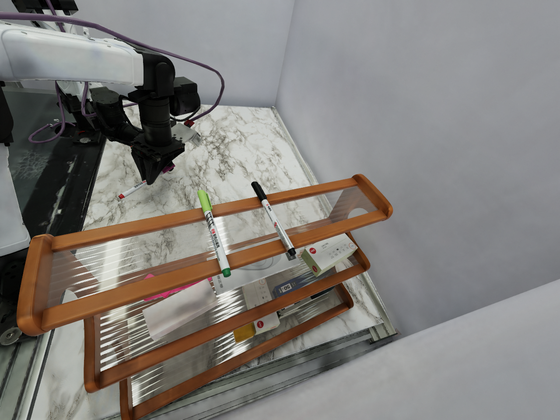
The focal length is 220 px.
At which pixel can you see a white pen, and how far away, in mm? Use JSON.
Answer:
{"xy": [269, 211], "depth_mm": 341}

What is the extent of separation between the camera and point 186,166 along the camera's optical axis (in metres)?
0.804

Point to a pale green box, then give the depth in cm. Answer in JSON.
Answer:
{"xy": [325, 258], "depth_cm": 44.6}

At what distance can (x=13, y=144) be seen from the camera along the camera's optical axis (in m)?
0.707

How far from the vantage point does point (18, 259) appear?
1.244 ft

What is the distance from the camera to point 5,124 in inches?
10.79

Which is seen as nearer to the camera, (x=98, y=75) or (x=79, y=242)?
(x=79, y=242)

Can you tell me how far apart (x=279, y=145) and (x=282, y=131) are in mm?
165

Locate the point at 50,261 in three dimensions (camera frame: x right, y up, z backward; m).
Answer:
(-0.252, -0.056, -0.246)

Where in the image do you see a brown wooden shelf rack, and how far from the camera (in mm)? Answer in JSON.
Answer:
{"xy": [121, 266], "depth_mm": 261}

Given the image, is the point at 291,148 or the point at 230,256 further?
the point at 291,148

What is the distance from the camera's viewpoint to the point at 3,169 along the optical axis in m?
0.309

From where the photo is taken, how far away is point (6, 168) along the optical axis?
1.023ft

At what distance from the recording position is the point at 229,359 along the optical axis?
0.447m

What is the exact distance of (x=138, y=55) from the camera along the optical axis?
1.194 ft

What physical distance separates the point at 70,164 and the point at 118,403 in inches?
26.93

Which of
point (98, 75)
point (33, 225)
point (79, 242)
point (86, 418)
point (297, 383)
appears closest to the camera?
point (79, 242)

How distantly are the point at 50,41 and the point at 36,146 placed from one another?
2.165 feet

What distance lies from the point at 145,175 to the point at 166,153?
9.0cm

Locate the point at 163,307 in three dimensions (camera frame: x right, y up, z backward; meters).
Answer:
(-0.177, -0.147, -0.339)
